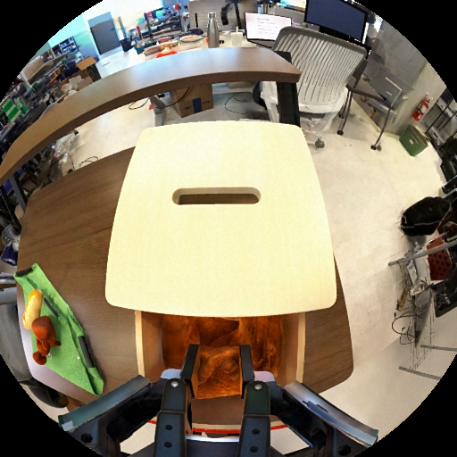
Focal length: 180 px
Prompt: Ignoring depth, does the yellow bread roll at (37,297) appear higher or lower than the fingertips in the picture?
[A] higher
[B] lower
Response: [A] higher

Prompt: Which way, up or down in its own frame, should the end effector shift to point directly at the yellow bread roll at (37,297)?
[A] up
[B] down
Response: [B] down

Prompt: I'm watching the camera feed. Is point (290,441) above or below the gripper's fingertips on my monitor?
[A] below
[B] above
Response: [A] below

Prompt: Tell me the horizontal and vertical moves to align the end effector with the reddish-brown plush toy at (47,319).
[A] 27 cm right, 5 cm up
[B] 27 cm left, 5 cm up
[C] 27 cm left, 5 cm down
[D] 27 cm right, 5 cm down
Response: [C] 27 cm left, 5 cm down

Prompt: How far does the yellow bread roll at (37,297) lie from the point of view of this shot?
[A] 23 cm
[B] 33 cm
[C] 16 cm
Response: [C] 16 cm

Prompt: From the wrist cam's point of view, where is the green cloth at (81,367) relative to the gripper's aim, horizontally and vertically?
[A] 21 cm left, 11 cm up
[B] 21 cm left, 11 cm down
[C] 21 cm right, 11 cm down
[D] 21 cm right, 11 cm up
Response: [B] 21 cm left, 11 cm down

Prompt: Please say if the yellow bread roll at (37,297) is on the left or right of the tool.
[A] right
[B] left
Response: [B] left

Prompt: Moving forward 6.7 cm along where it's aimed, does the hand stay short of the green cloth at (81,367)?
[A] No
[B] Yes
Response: [A] No

